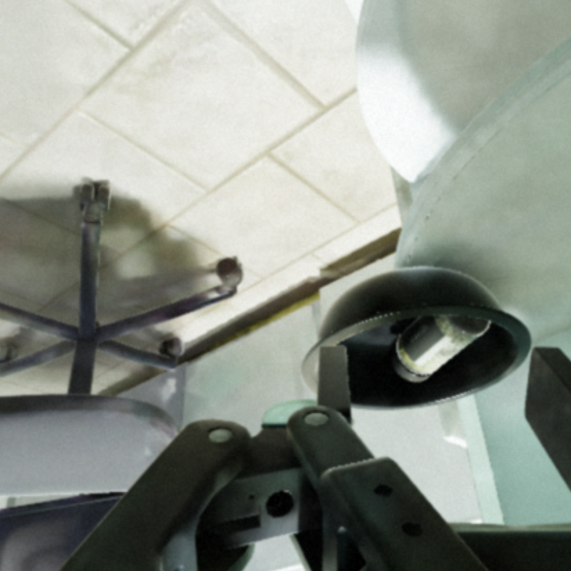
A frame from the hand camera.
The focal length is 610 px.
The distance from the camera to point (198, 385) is 1.665 m.
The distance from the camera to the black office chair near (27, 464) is 1.145 m.
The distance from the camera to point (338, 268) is 1.522 m.
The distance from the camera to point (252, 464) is 0.115 m.
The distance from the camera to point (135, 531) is 0.091 m.
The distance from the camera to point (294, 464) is 0.116 m.
